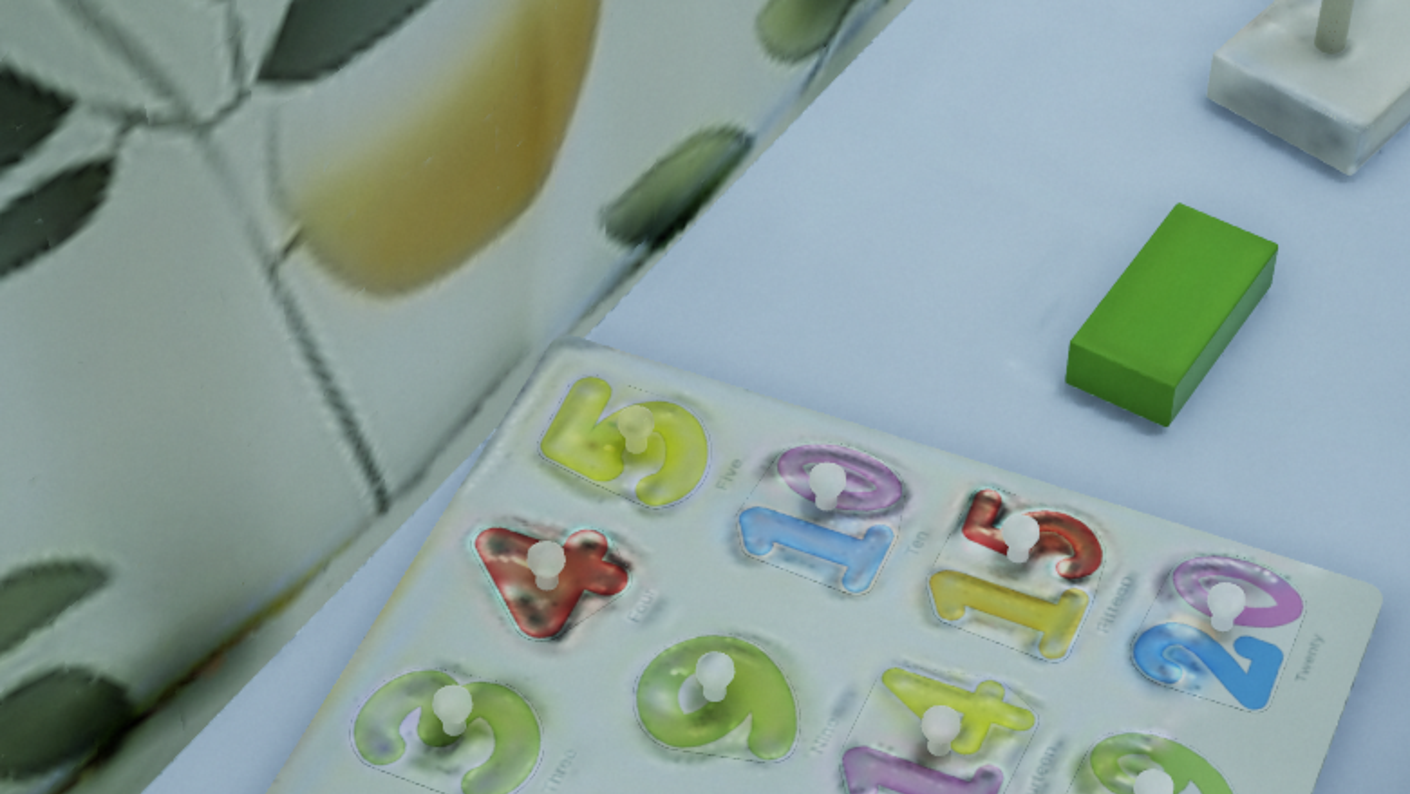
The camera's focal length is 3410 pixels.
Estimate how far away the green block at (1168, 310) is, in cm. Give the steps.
True span ≈ 3.2 cm
Opposite edges: (1121, 276), (1223, 351)
Span in pixels = √((1223 - 1121)² + (351 - 276)²) = 127 px
Distance = focal length × true span / span in pixels = 3410 × 3.2 / 127 = 85.9 cm
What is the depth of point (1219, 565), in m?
0.806
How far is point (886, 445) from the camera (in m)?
0.825
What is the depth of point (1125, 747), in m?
0.769
